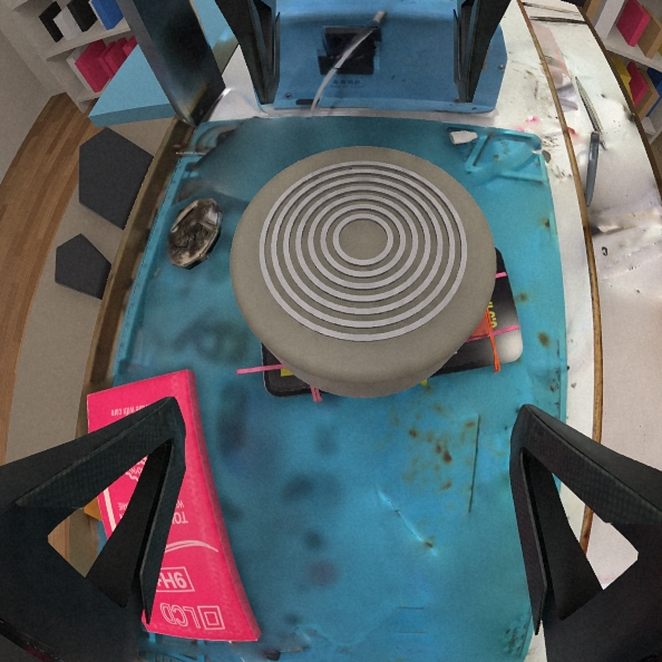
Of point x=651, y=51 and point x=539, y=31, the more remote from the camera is point x=651, y=51.
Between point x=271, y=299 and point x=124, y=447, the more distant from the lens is point x=271, y=299.
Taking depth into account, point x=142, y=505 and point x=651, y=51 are 168 centimetres apart.
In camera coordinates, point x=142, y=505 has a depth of 8 centimetres.
